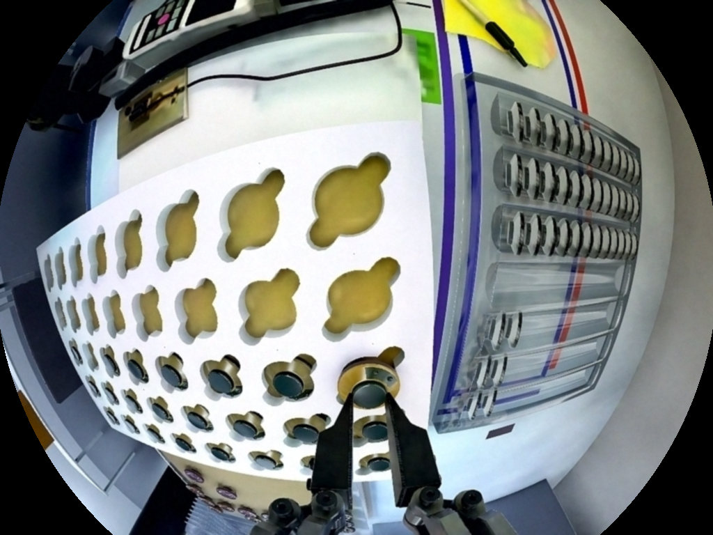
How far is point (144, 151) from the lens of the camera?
157mm

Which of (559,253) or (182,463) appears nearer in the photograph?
(559,253)

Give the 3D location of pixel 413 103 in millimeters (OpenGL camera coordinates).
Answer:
(42, 121, -153)

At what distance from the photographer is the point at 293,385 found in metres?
0.126

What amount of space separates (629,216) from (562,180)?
0.404ft

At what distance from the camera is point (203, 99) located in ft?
0.488

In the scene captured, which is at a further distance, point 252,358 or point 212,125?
point 212,125

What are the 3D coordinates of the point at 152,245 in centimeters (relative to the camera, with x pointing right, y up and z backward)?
(-11.6, 1.2, -10.8)

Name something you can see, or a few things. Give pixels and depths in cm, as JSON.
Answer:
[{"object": "small tan plate", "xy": [168, 111], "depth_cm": 14.5}]

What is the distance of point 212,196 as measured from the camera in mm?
103

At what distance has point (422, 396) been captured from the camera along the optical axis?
131mm

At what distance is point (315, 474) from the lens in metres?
0.062

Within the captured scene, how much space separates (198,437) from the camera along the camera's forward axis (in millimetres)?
150

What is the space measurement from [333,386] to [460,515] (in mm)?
97

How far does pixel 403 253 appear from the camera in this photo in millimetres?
109

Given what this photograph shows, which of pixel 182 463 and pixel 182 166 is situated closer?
pixel 182 166

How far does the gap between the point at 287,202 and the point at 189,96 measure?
0.567ft

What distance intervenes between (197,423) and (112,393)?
13.1 centimetres
